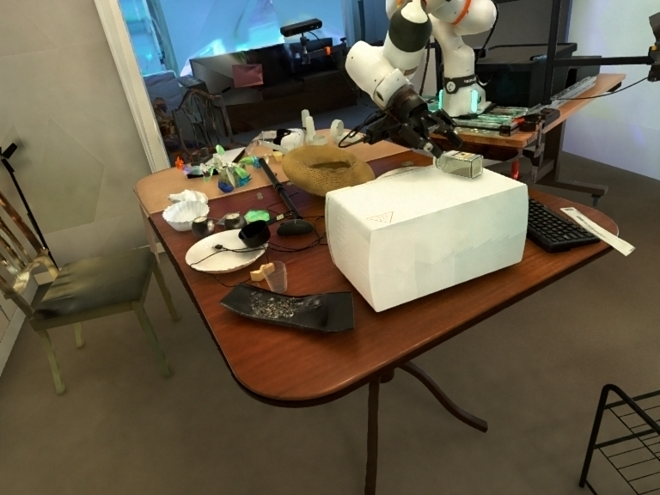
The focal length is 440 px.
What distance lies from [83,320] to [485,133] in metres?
1.71

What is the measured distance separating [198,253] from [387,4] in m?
0.85

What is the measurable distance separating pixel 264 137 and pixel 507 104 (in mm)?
1038

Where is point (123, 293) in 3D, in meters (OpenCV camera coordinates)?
(-0.818, 0.182, 1.754)

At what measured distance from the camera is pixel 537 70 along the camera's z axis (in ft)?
5.61

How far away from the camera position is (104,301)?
68.57 inches

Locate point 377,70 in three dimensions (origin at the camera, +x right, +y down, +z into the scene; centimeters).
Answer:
(11.0, -40.7, 102.2)

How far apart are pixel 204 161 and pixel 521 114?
1278mm

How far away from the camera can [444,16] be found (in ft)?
4.90

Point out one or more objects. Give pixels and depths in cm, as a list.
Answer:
- small black measuring cup [257, 228]: 122.5 cm
- clear bottle [461, 165]: 93.9 cm
- white fluted bowl [183, 213]: 145.3 cm
- white toaster oven [450, 235]: 86.6 cm
- black wire rack [640, 411]: 102.3 cm
- black tray [287, 311]: 93.5 cm

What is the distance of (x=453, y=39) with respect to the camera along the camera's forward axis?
5.310ft

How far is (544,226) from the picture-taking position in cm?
109.0

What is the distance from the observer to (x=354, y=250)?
873 millimetres

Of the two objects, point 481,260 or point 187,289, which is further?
point 187,289

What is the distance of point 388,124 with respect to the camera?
1.07m

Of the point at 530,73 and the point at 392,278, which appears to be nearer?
the point at 392,278

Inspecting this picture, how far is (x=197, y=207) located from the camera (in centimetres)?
145.0

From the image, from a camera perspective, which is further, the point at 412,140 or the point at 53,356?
the point at 53,356
